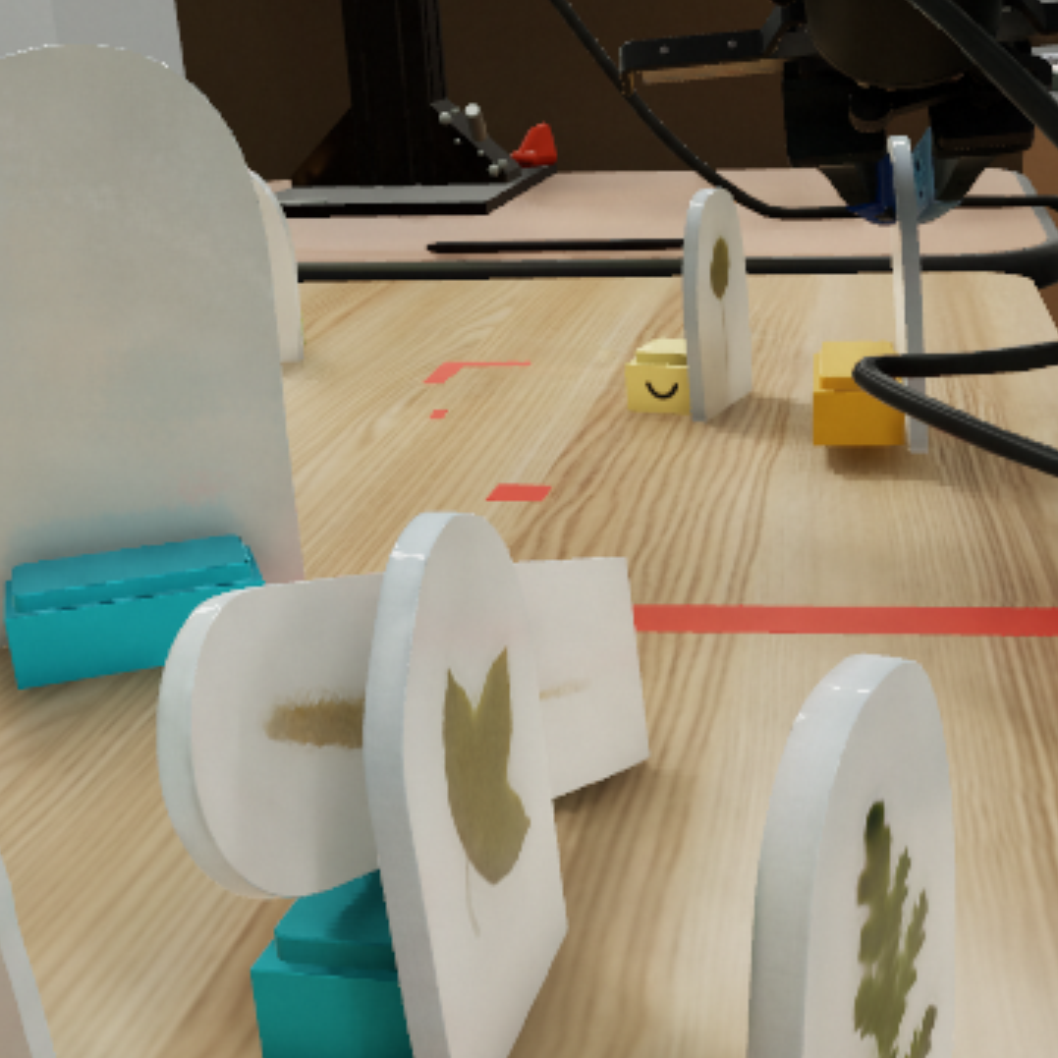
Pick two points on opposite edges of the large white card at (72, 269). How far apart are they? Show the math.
Physical size ~ 15.4 cm
Edges: (28, 50), (152, 668)
Size in the image = sqrt((152 - 28)**2 + (668 - 50)**2) = 630 px
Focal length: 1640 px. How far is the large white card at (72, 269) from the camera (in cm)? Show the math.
Depth = focal length * physical size / size in the image = 1640 * 15.4 / 630 = 40.1 cm
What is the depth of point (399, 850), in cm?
22.8
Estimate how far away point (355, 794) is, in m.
0.263
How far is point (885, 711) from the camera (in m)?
0.173
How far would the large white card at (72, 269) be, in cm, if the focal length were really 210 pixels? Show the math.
Depth = focal length * physical size / size in the image = 210 * 15.4 / 630 = 5.1 cm
